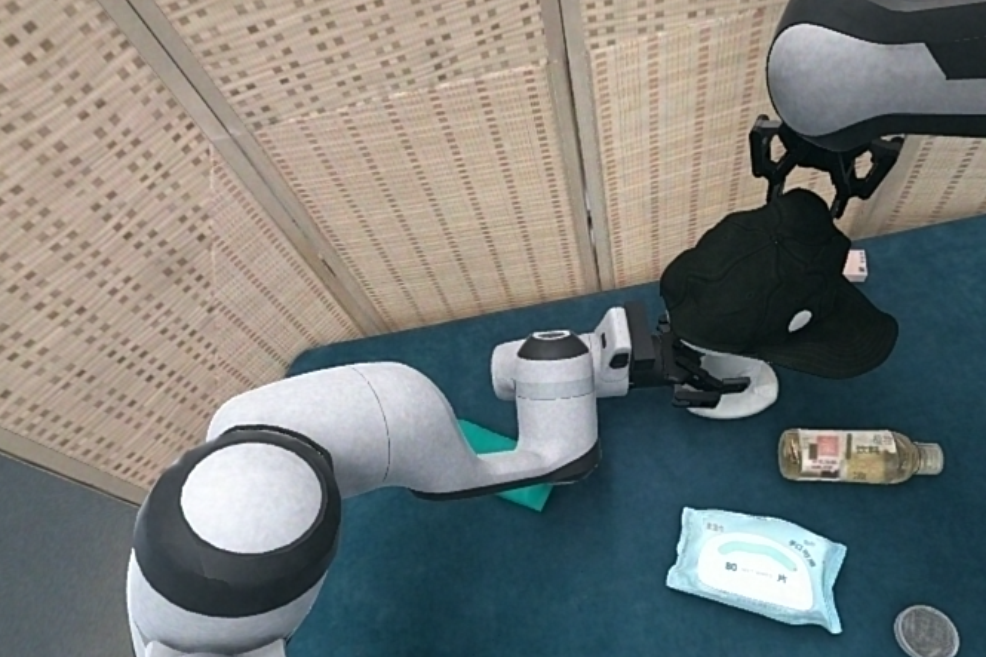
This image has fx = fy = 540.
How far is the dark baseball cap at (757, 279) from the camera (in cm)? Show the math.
Actual span ≈ 19.3 cm
Endpoints: (722, 218), (812, 374)
Span in the image = √((812 - 722)² + (374 - 218)²) = 180 px
Distance from the camera = focal length · actual span / span in the image = 540 · 19.3 / 180 = 57.9 cm
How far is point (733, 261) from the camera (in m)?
0.572
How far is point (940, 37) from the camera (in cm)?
25.1
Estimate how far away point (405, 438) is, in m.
0.447
